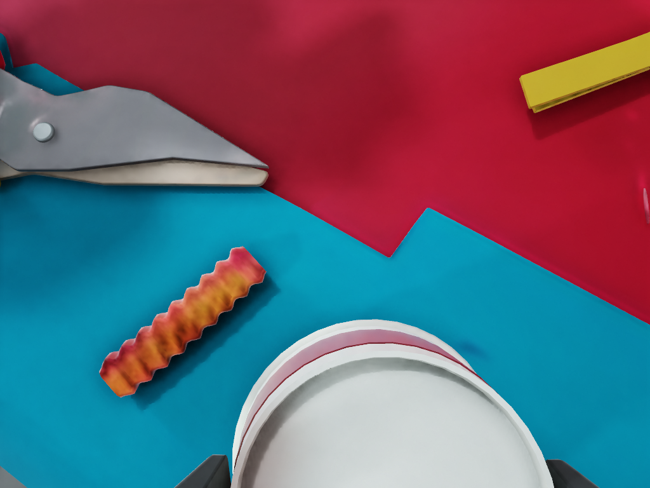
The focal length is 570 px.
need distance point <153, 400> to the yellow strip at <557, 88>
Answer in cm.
17.4 centimeters.
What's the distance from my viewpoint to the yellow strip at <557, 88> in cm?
19.7 centimeters.
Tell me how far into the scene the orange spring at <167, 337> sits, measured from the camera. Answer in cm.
18.4 centimeters.
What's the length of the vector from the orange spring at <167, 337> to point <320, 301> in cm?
5.2 centimeters.
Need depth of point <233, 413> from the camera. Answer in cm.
18.8 centimeters.
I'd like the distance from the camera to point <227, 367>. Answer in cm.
19.2 centimeters.
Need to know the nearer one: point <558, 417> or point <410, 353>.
Point <410, 353>.
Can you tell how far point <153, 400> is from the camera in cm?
19.1 centimeters.
